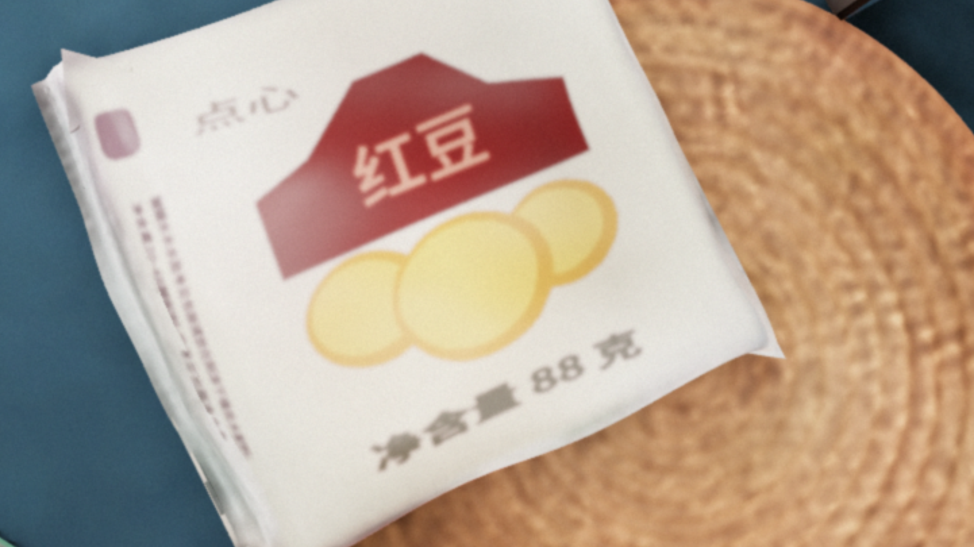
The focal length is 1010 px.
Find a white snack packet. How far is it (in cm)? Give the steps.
Location: (287, 195)
Endpoints: (133, 344), (654, 92)
Size in the image = √((654 − 133)² + (344 − 92)²) = 579 px
Real size ≈ 9.1 cm
Distance = focal length × real size / size in the image = 1010 × 9.1 / 579 = 15.9 cm
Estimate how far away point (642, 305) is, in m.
0.156
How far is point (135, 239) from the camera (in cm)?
14.8
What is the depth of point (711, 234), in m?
0.163
